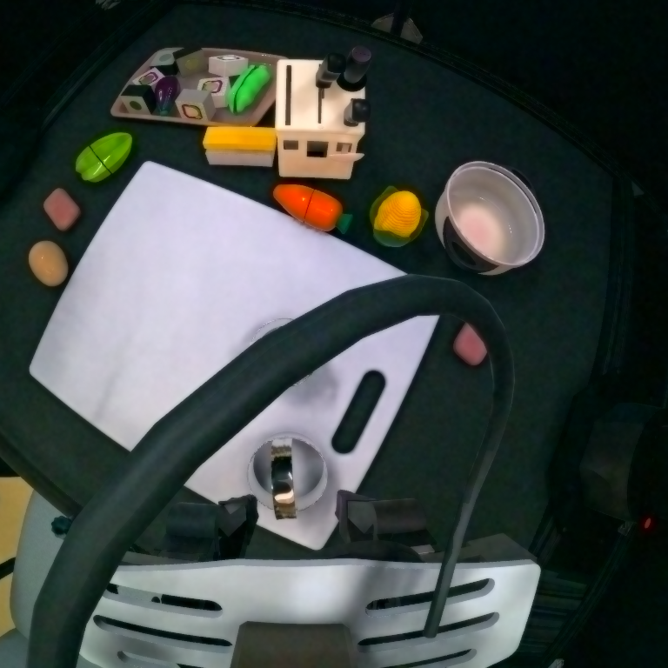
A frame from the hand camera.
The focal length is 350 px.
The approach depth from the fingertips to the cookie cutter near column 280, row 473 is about 34 millimeters.
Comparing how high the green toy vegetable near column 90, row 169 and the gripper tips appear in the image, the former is higher.
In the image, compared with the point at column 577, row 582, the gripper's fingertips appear higher.
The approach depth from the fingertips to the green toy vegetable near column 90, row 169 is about 95 millimeters.
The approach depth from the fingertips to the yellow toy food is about 56 millimeters.
